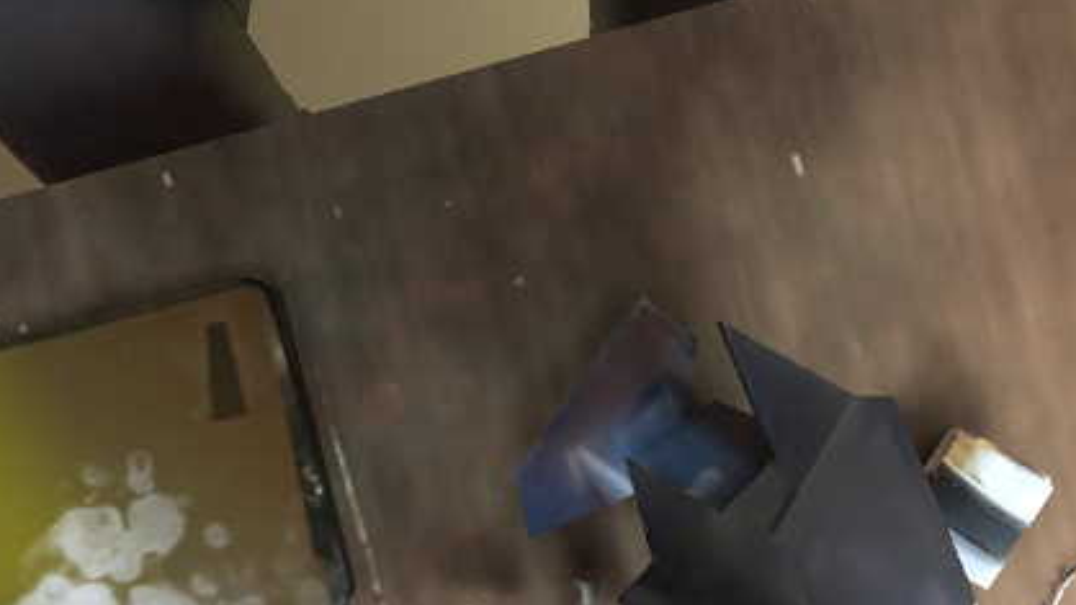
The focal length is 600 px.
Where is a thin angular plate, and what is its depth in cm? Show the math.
Position in the image: (590, 451)
Edge pixels: (530, 540), (681, 329)
Span in pixels = √((681 − 530)² + (540 − 329)²) = 259 px
Physical span ≈ 5.0 cm
Distance from the camera = focal length × physical span ÷ span in pixels = 600 × 5.0 ÷ 259 = 11.6 cm
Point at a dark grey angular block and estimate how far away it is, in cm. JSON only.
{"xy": [853, 544], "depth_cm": 7.5}
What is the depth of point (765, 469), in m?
0.076
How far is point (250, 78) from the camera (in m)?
0.230
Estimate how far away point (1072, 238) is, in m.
0.120
